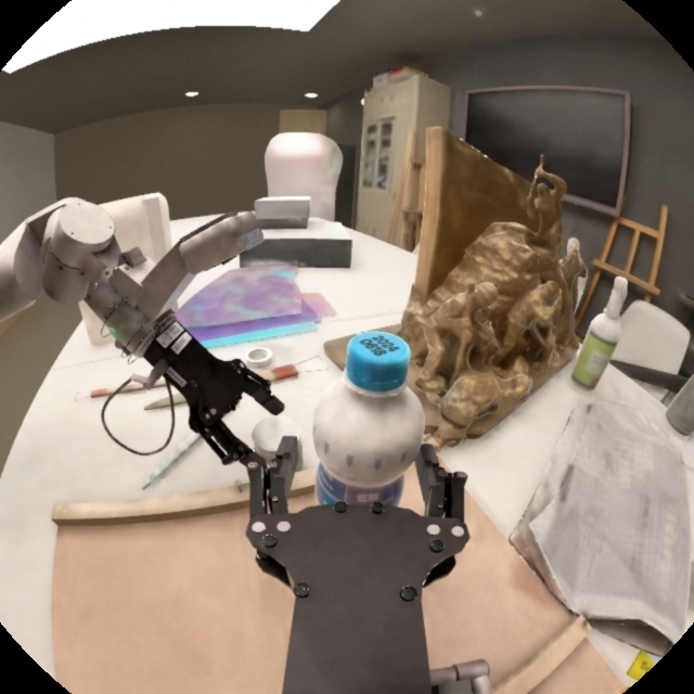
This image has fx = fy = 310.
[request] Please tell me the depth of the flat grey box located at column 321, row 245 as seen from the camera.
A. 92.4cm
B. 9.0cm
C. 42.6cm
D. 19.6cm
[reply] A
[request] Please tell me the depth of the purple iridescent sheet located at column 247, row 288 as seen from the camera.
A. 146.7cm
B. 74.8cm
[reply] B
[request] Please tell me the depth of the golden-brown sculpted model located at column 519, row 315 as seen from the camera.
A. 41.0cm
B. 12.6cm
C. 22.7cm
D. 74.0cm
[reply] A
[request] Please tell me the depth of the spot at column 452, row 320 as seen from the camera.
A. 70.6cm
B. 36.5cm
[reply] B
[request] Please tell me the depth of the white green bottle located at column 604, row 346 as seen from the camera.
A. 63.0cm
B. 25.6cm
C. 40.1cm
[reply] C
